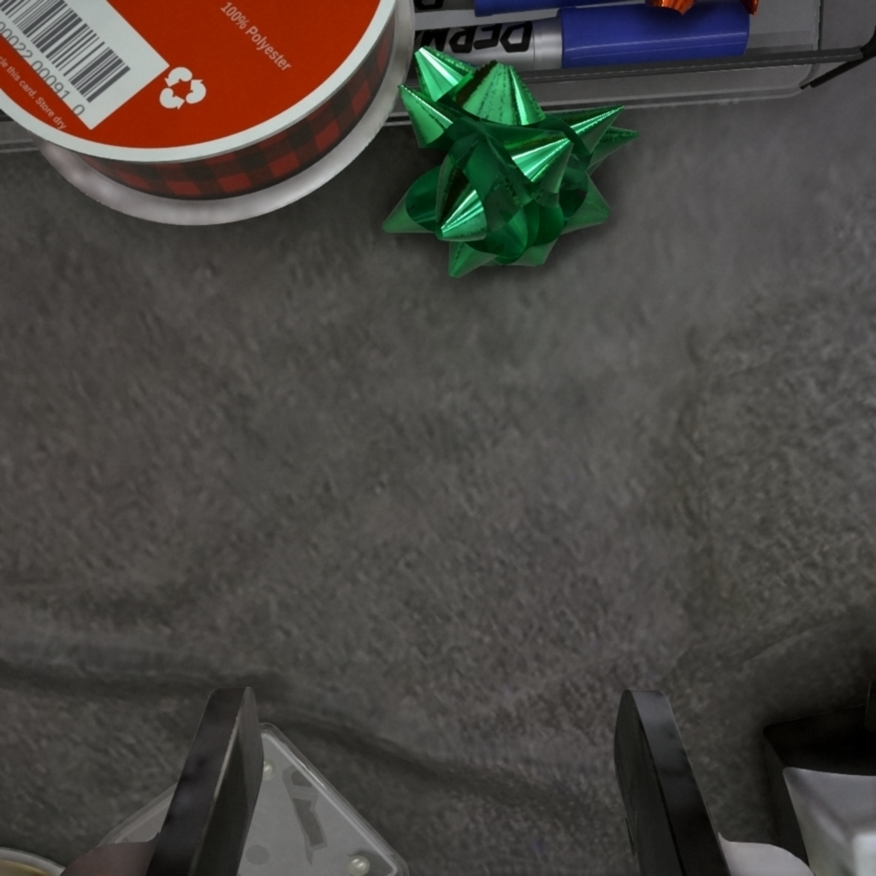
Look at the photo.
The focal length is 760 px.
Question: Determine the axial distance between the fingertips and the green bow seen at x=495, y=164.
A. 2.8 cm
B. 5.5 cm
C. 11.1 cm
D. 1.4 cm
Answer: C. 11.1 cm

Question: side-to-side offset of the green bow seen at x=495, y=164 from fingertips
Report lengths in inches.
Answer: Right: 0.6 in.

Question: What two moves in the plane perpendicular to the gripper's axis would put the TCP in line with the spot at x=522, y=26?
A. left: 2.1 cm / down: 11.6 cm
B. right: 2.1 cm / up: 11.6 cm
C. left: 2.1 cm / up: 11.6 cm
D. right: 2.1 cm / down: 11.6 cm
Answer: B. right: 2.1 cm / up: 11.6 cm

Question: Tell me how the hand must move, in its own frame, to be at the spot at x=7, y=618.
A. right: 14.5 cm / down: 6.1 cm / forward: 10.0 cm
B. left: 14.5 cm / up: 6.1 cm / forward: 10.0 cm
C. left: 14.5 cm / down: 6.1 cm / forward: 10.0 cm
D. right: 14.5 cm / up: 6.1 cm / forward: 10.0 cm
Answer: C. left: 14.5 cm / down: 6.1 cm / forward: 10.0 cm

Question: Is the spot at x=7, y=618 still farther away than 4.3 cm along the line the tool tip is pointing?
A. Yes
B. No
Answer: A. Yes

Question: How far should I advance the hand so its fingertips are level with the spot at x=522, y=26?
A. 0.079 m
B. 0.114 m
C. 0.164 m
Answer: B. 0.114 m

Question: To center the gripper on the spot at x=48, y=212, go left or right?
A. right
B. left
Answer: B. left

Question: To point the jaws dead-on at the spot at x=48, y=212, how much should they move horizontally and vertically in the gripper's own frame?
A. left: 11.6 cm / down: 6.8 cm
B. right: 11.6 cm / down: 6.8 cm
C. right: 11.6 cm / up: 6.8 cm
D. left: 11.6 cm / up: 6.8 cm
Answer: D. left: 11.6 cm / up: 6.8 cm

